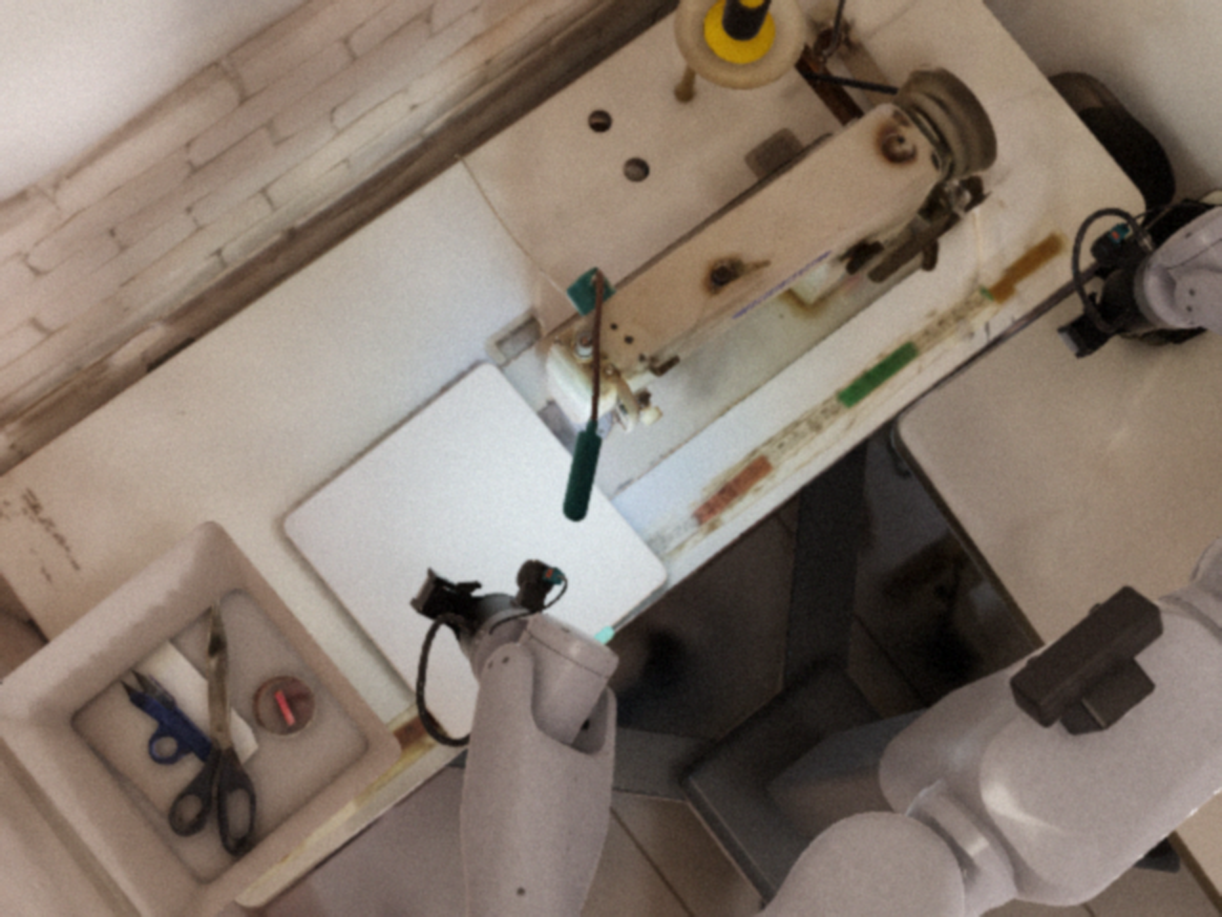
Q1. What's the round cup's width?
A1. 0.06 m.

Q2. how far apart the thread stand at (747, 73) and the large scissors at (220, 671)
A2. 0.77 m.

